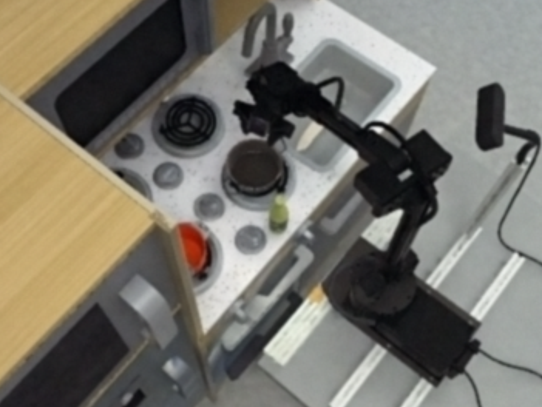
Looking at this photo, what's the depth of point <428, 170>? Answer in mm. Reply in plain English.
756 mm.
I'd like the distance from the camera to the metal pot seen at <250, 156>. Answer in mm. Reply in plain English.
Somewhere near 1200 mm.
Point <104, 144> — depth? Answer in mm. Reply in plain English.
938 mm, roughly.
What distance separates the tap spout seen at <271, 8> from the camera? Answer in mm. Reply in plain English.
1136 mm.
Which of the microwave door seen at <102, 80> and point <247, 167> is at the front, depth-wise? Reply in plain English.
The microwave door seen at <102, 80> is nearer.
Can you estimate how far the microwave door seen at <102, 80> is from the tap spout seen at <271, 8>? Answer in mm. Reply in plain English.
Approximately 391 mm.
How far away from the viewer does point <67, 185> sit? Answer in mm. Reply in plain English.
686 mm from the camera.
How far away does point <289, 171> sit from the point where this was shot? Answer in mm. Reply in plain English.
I'd say 1204 mm.
